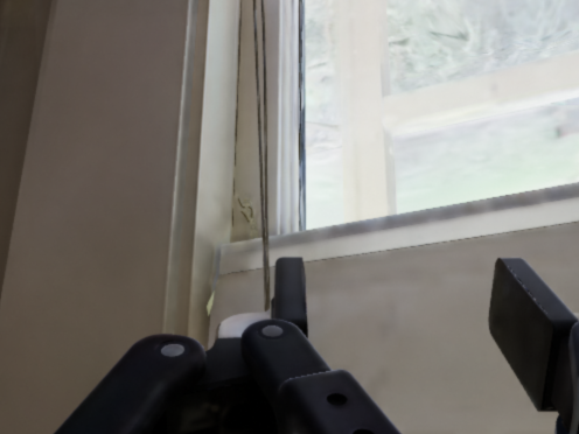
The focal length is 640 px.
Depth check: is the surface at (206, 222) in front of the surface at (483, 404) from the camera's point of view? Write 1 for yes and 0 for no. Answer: 0
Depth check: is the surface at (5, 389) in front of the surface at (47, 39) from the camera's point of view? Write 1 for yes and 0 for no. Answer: 1
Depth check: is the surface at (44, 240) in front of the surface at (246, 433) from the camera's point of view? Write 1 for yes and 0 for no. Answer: 0
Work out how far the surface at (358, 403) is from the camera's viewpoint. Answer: 0.094 m, roughly.
